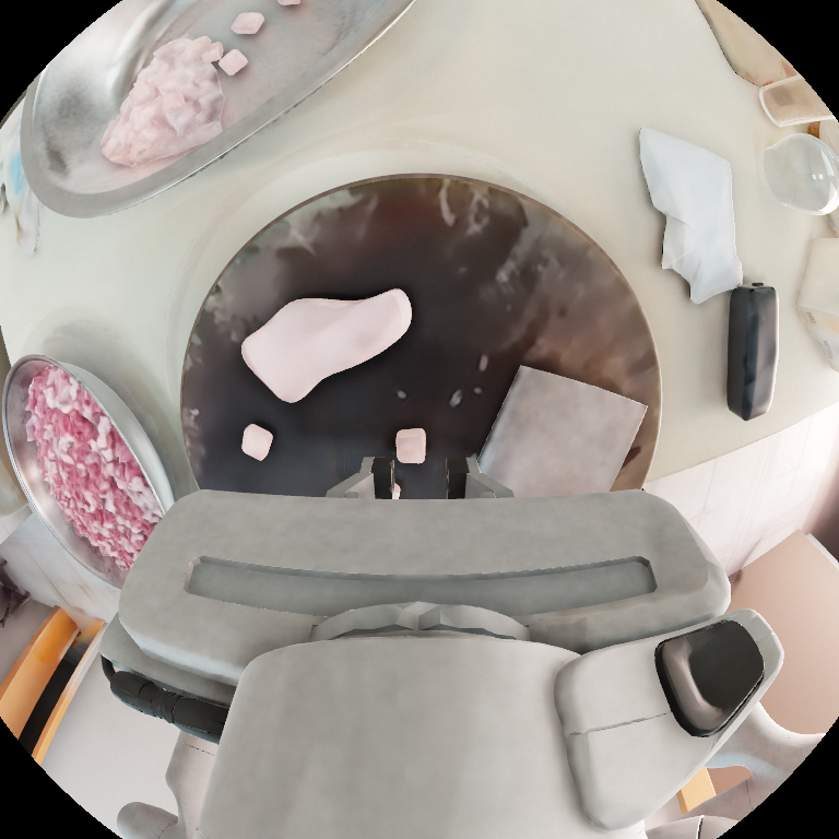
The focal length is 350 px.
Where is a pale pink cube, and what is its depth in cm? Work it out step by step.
Location: (411, 445)
Endpoints: (410, 429), (410, 462)
Apparent size = 462 − 429 = 33 px
Actual size ≈ 1.8 cm
Depth = focal length × actual size / apparent size = 350 × 1.8 / 33 = 19.1 cm
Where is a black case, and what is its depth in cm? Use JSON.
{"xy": [760, 365], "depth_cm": 18.4}
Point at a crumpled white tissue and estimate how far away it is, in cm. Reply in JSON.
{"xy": [695, 190], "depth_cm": 15.4}
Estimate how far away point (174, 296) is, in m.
0.195
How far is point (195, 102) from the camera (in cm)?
12.8
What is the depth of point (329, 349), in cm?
16.3
